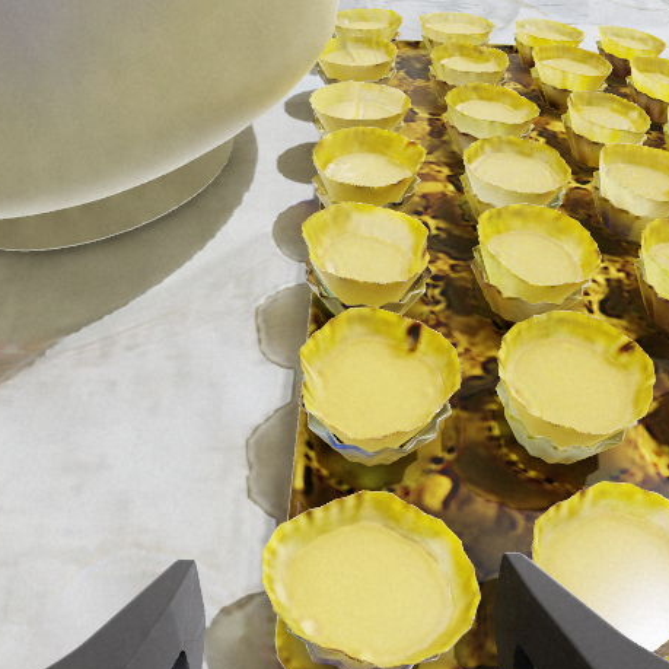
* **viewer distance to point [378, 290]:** 19.5 centimetres
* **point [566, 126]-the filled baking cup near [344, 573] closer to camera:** the filled baking cup near [344, 573]
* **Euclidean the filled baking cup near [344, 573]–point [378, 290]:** 8.4 centimetres
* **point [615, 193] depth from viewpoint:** 23.5 centimetres
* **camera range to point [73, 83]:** 15.9 centimetres
